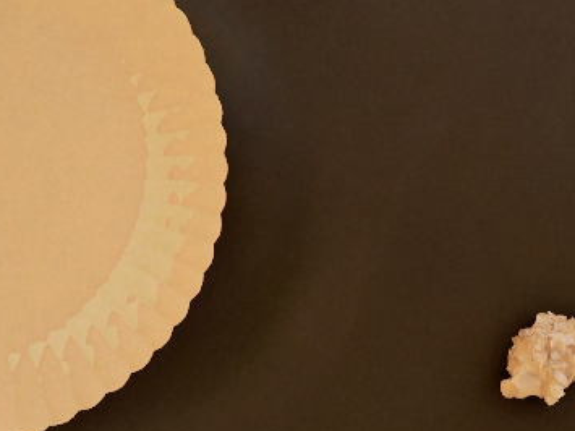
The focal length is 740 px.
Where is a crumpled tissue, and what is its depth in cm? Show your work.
Position in the image: (536, 349)
Edge pixels: (539, 397), (560, 316)
Apparent size = √((560 - 539)² + (397 - 316)²) = 84 px
Actual size ≈ 3.0 cm
Depth = focal length × actual size / apparent size = 740 × 3.0 / 84 = 26.4 cm
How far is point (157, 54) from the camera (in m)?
0.251
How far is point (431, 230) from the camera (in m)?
0.280
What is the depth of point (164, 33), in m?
0.248
